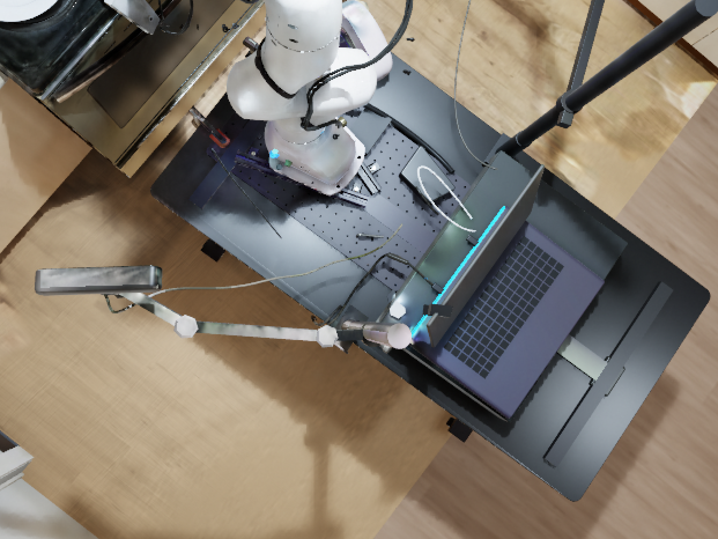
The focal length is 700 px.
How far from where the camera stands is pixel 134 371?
89.41 inches

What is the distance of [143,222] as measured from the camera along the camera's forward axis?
7.560 ft

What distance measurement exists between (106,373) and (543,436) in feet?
4.622

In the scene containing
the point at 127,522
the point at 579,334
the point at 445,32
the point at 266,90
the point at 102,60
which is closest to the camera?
the point at 266,90

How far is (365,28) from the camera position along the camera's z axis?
1.513 m

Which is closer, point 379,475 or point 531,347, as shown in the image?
point 531,347

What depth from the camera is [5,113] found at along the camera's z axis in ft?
5.269

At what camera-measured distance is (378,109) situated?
1.554 meters

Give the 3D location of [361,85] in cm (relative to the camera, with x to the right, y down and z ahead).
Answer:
(0.4, -31.0, 116.9)

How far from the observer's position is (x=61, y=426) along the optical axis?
88.06 inches

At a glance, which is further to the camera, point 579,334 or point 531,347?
point 579,334

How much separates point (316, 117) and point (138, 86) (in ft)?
2.580

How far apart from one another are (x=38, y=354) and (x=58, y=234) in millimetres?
394

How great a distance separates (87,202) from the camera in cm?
228.9

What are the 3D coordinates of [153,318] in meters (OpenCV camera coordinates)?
(-0.676, 0.161, 2.288)

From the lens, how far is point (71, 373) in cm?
225.0

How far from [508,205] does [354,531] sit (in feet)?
4.318
